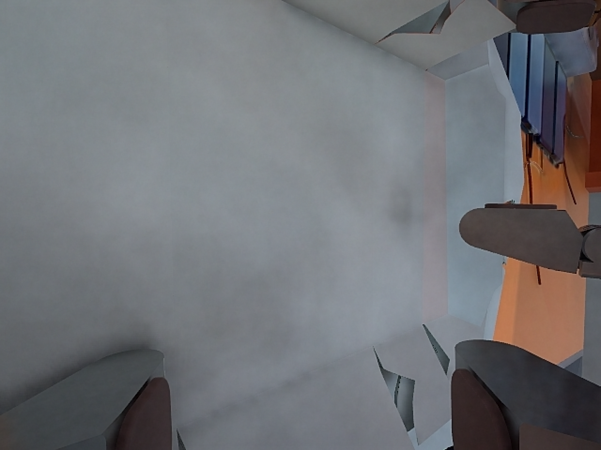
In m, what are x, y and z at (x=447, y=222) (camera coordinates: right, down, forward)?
(0.108, -0.002, 0.254)

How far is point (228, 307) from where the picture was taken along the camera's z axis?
0.138 meters

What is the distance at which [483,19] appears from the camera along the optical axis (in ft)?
0.576

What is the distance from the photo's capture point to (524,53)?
444 millimetres

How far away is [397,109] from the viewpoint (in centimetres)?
20.9

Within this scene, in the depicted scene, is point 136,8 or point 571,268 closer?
point 136,8

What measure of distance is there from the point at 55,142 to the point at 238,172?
0.198 feet

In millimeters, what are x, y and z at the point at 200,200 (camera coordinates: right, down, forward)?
(-37, -9, 129)

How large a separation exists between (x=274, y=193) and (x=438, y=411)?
0.163m

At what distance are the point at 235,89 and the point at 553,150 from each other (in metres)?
0.606

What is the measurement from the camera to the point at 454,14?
0.556 ft

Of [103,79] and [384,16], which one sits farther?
[384,16]

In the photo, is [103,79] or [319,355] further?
[319,355]

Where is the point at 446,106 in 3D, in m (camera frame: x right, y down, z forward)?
(0.105, -0.086, 0.248)

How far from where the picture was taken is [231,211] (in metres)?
0.137

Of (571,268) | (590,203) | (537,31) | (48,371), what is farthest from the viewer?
(590,203)

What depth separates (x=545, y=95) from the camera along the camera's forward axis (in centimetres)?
51.7

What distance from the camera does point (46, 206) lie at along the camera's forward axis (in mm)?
98

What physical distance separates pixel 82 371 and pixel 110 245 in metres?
0.037

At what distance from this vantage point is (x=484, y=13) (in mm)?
171

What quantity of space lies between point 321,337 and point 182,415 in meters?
0.072

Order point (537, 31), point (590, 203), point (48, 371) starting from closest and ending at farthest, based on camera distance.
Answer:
point (48, 371)
point (537, 31)
point (590, 203)

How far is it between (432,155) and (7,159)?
8.87 inches
